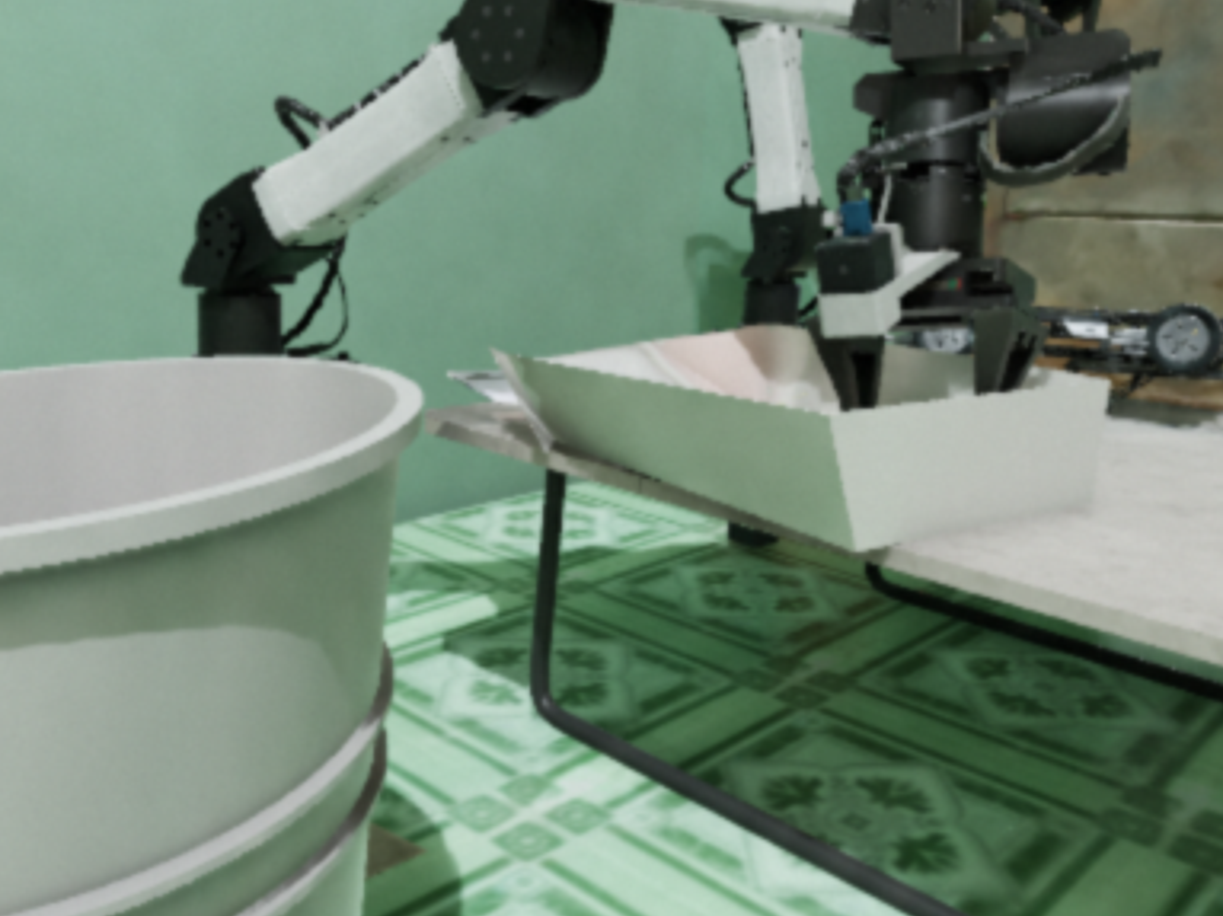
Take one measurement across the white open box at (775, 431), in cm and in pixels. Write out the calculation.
True size ≈ 34.8 cm
Edge pixels: (511, 388), (1095, 483)
Size in the image = √((1095 − 511)² + (483 − 388)²) = 592 px
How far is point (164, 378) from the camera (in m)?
0.562
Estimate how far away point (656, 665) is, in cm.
98.7
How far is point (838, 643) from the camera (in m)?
1.050
